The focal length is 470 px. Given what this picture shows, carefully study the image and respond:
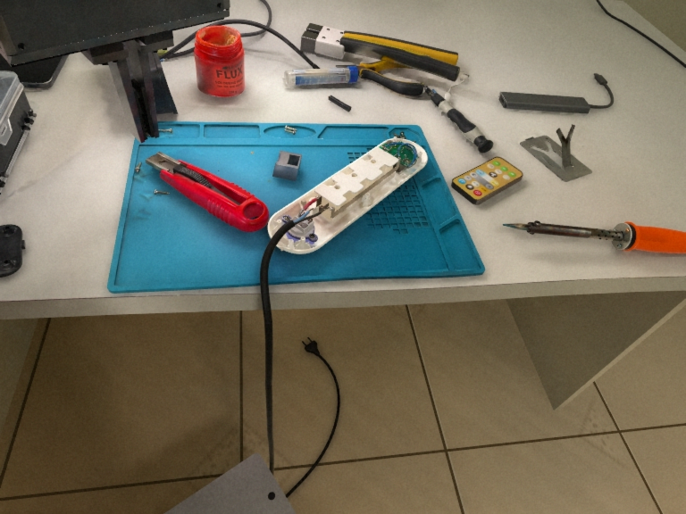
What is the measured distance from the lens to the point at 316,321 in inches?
50.44

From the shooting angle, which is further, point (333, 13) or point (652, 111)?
point (333, 13)

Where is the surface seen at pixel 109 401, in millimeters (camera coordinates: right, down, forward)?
(-535, 330, 1072)

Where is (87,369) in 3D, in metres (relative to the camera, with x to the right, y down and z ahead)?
(-0.608, 0.268, 1.113)

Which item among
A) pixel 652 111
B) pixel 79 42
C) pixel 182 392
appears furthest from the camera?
pixel 182 392

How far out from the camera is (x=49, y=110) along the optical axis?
1.679ft

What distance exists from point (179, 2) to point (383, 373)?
1014mm

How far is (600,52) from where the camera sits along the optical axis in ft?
2.638

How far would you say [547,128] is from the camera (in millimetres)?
619

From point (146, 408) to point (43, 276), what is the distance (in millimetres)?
800

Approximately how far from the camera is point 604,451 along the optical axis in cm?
114.4

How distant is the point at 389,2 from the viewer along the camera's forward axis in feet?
2.717

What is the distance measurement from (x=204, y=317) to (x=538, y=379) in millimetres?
907

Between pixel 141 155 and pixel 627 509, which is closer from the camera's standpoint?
pixel 141 155

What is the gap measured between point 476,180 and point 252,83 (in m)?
0.309

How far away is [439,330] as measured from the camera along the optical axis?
131.4 cm

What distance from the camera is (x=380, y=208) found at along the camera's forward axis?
47.5cm
